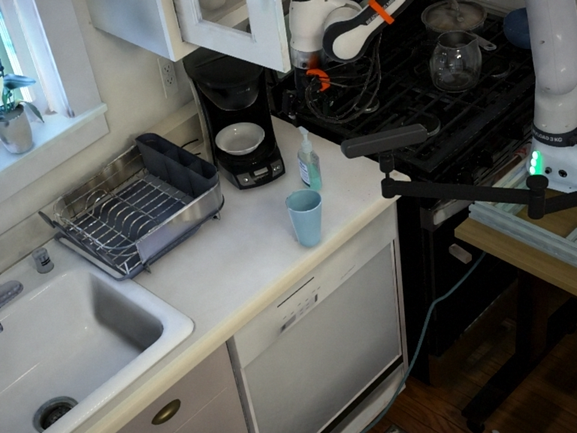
How much is the distance from the potted plant seen at (14, 114) to the spot at (130, 17), in m? No need to be exact.
Answer: Around 0.4 metres.
Along the viewing direction, how far away is the steel dish rack seen at (119, 171), in m? No need to be exact.
Answer: 2.6 metres, roughly.
Estimate depth: the black stove seen at (481, 121). (Unit: m) No need to be exact.
Answer: 2.7 metres.
How far would I have to move to get from the black stove seen at (481, 121) to the cutlery caddy seen at (176, 168) in a straight line, in m? No need to be exact.
Answer: 0.8 metres or so.
How much distance separates the camera from the spot at (275, 98), in m? No need to be exact.
Answer: It's roughly 2.9 metres from the lens.
what is distance between the glass coffee carafe seen at (457, 59) and the steel dish rack seen at (119, 171)
(Unit: m) No need to be exact.
Answer: Roughly 1.0 metres.
How far back from the lens is the glass coffee carafe seen at (457, 59), in m? No need to be exact.
Answer: Roughly 2.7 metres.
